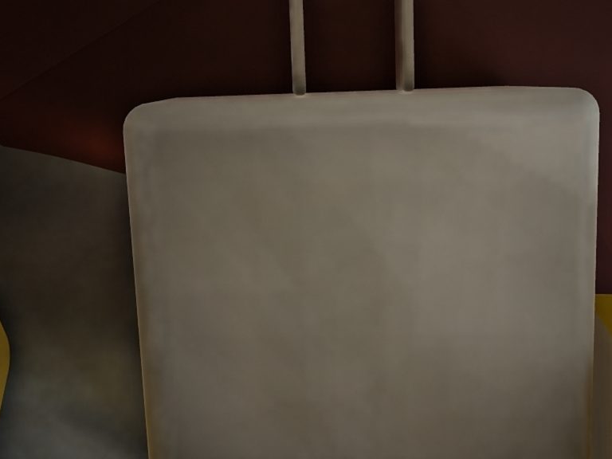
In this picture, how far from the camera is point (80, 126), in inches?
That's 4.4 inches.
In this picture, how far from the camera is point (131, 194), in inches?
That's 3.3 inches.
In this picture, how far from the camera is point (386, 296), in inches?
That's 3.4 inches.
